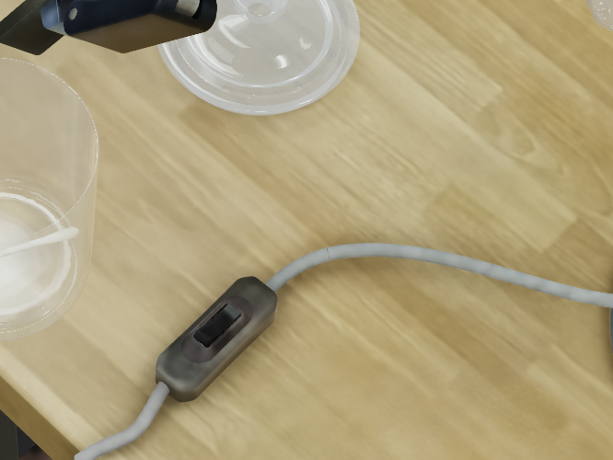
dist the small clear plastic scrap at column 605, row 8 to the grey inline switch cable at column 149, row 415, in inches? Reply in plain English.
I get 11.8 inches.
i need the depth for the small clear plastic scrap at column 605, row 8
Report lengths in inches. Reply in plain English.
Looks like 46.1 inches.
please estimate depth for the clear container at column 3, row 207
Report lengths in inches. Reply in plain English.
Approximately 42.9 inches.
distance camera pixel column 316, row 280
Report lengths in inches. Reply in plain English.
Depth: 43.1 inches.
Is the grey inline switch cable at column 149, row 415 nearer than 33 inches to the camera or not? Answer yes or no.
No
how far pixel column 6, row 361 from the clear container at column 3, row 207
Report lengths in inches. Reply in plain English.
I get 2.8 inches.
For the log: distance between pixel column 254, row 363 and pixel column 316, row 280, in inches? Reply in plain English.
My estimate is 1.9 inches.
